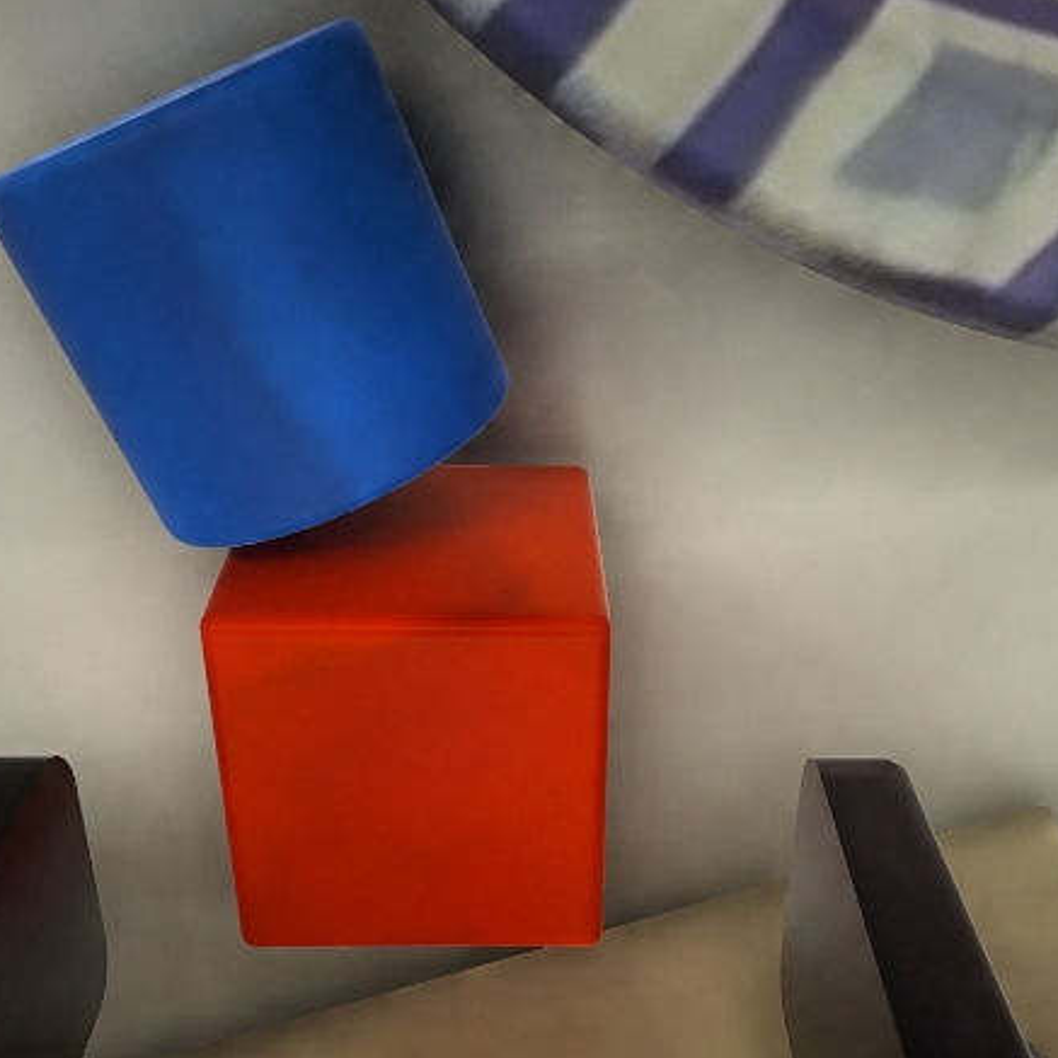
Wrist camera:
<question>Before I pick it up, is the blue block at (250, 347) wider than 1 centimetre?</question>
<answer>Yes.</answer>
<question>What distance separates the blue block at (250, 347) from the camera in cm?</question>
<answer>8.9 centimetres.</answer>
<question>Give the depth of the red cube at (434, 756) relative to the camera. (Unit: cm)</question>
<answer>10.2 centimetres.</answer>
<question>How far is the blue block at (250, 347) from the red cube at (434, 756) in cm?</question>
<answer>3.2 centimetres.</answer>
